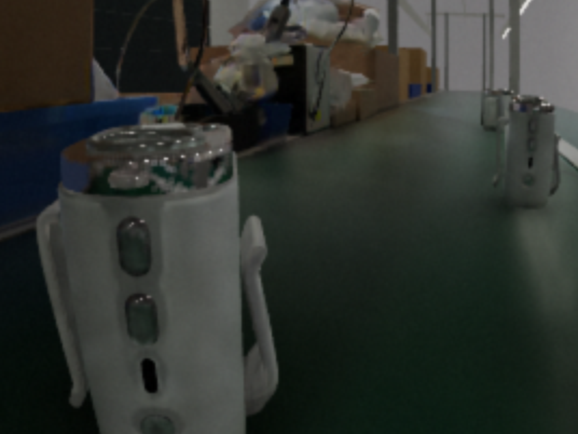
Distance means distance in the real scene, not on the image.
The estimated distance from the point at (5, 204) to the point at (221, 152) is 26.4cm.
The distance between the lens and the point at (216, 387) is 10.0cm.
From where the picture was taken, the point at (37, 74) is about 23.1cm away.
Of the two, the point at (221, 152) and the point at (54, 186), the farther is the point at (54, 186).
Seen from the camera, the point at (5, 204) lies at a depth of 28.8cm.
